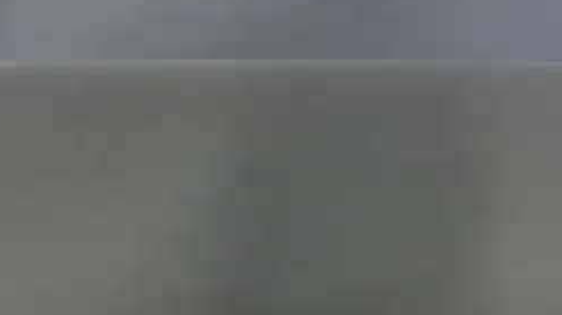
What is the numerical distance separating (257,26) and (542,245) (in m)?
0.352

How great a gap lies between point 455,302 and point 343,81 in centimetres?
6.8

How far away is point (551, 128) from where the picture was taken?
14.8 centimetres

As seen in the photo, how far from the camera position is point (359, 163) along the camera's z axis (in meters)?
0.142

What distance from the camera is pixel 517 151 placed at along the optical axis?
5.60 inches

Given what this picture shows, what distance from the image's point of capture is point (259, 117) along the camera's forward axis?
0.156 metres

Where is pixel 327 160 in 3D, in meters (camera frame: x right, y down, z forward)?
(0.009, 0.001, 0.143)

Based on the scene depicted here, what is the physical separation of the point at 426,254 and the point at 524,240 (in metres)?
0.018

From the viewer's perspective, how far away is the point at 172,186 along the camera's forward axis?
0.140m

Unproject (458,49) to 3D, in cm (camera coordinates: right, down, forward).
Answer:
(10.7, -6.5, 44.1)

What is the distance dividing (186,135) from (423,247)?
0.055m

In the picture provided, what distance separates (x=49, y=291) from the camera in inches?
5.02

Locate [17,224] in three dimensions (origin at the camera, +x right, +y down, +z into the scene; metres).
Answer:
(-0.048, 0.013, 0.137)

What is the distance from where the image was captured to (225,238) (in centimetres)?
13.1

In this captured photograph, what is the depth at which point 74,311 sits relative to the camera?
12.5cm

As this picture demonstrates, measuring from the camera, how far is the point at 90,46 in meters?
0.461
